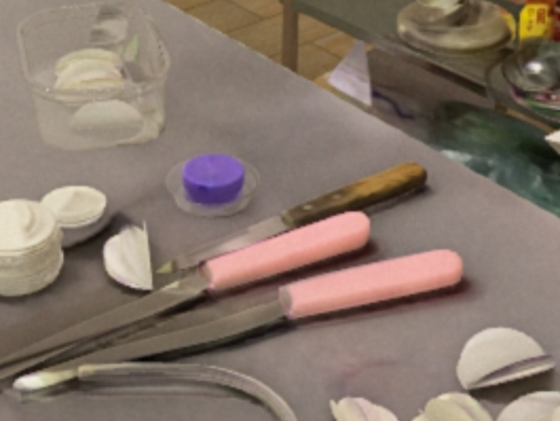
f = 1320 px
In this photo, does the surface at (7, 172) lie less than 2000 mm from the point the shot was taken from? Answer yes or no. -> yes
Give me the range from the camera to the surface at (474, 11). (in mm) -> 1993
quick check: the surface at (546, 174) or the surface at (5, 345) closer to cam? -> surface at (5, 345)
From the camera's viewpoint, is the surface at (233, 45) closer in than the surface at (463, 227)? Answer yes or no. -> no
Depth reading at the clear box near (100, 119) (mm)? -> 887
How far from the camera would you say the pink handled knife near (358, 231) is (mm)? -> 791
